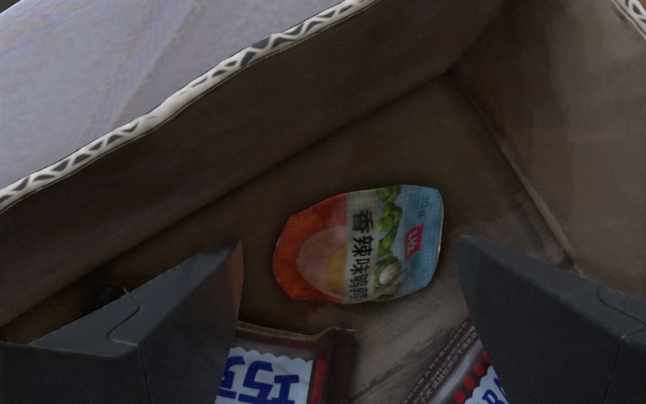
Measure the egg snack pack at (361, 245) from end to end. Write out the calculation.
True span ≈ 4.9 cm
Edges: (274, 253), (440, 238)
Span in the image = sqrt((440 - 274)^2 + (253 - 238)^2) = 167 px
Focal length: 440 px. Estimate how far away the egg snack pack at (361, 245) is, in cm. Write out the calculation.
Distance from the camera = focal length * true span / span in the image = 440 * 4.9 / 167 = 12.9 cm
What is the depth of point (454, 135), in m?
0.141
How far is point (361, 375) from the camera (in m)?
0.137
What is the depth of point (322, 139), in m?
0.137
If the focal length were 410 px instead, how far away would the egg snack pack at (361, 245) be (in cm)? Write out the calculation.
Distance from the camera = focal length * true span / span in the image = 410 * 4.9 / 167 = 12.0 cm
